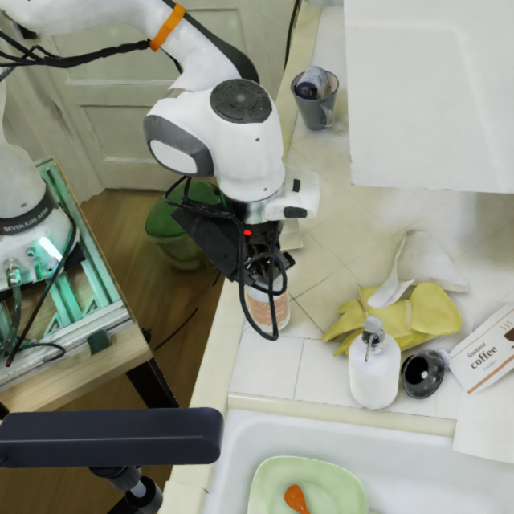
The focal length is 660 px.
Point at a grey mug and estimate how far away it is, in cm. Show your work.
Location: (322, 113)
Endpoints: (296, 102), (336, 99)
Apparent size = √((336 - 296)² + (102 - 99)²) = 40 px
Real size ≈ 8.2 cm
Depth = focal length × real size / apparent size = 660 × 8.2 / 40 = 135.3 cm
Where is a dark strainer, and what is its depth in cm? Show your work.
Location: (417, 371)
Endpoints: (418, 352), (429, 396)
Apparent size = √((429 - 418)² + (396 - 352)²) = 45 px
Real size ≈ 7.1 cm
Depth = focal length × real size / apparent size = 660 × 7.1 / 45 = 104.1 cm
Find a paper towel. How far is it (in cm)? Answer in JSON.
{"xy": [416, 254], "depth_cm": 118.3}
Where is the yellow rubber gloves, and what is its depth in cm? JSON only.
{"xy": [434, 313], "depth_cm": 106.0}
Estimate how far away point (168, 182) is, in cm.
259.1
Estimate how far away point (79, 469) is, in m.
2.001
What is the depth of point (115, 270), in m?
2.448
